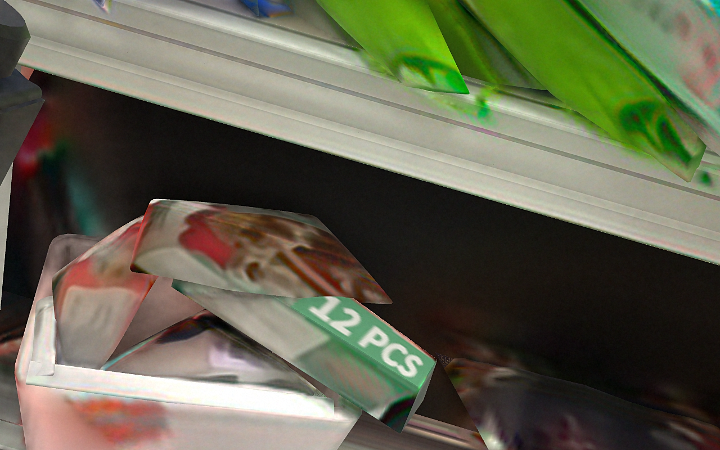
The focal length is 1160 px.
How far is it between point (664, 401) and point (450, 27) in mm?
413

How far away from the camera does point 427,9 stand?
59.8 cm

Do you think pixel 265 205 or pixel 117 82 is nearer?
pixel 117 82

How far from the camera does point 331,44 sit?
2.094 ft

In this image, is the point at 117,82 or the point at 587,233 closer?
the point at 117,82

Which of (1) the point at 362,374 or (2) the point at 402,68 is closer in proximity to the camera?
(2) the point at 402,68

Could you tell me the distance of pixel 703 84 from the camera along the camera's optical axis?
0.577 metres

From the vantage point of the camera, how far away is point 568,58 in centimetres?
60.4

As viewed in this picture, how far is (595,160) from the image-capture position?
2.083 feet

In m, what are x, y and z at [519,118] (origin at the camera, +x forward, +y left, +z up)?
(0.627, -0.086, 0.057)

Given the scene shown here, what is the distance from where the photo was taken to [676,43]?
569mm

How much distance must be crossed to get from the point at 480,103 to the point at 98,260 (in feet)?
0.998

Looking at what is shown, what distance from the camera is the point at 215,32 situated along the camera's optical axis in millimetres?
623

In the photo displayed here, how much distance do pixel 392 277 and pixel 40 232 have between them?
280 mm

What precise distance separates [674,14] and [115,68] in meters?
0.299

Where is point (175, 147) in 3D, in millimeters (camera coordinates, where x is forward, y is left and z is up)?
(852, 135, 57)

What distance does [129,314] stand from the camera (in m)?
0.778
